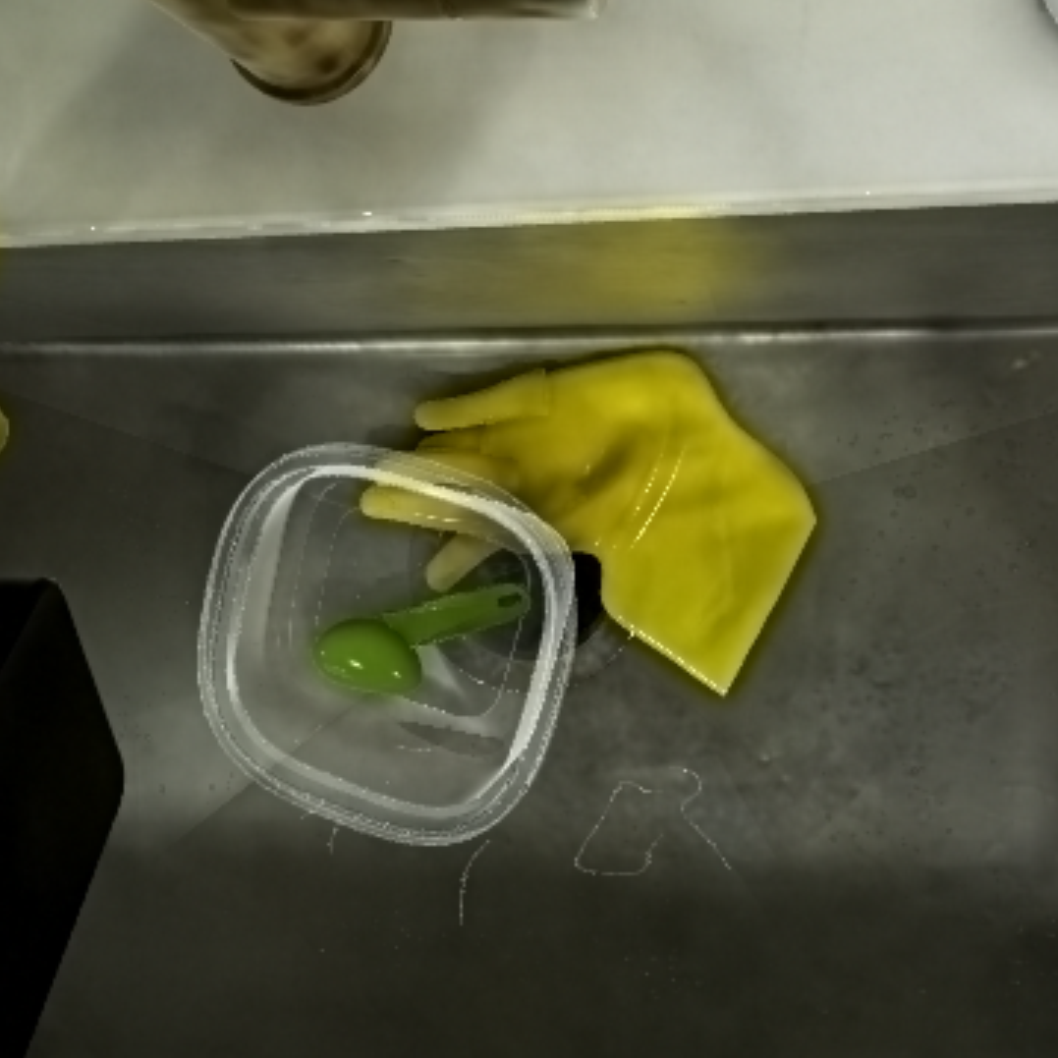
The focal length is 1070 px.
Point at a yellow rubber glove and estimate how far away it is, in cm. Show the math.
Position in the image: (593, 461)
Edges: (513, 378), (780, 591)
Size in the image = sqrt((780 - 513)^2 + (591 - 378)^2) = 342 px
Actual size ≈ 15.9 cm
Distance = focal length * actual size / size in the image = 1070 * 15.9 / 342 = 49.7 cm
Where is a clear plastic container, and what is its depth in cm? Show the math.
Position in the image: (355, 747)
Edges: (206, 591), (565, 694)
Size in the image = sqrt((565 - 206)^2 + (694 - 591)^2) = 373 px
Actual size ≈ 17.0 cm
Distance = focal length * actual size / size in the image = 1070 * 17.0 / 373 = 48.8 cm
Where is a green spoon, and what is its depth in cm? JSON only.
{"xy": [384, 655], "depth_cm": 51.2}
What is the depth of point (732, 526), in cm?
49.9
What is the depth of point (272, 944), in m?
0.545
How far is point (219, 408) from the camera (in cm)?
55.2
